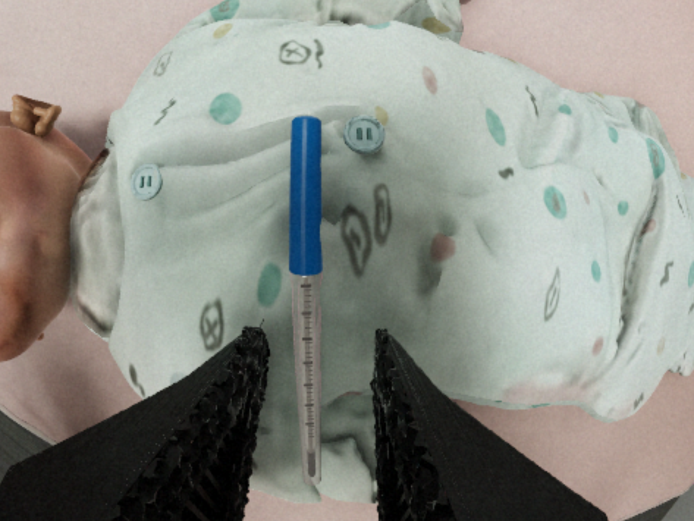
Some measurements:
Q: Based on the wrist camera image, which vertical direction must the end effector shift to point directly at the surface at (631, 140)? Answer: Up.
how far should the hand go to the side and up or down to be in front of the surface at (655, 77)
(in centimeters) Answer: 25.2 cm to the right; 11.5 cm up.
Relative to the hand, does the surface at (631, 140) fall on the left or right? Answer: Right.
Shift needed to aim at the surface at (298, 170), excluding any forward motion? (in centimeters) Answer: 0.5 cm to the left; 4.9 cm up.
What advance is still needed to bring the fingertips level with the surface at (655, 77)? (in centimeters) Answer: 13.5 cm.
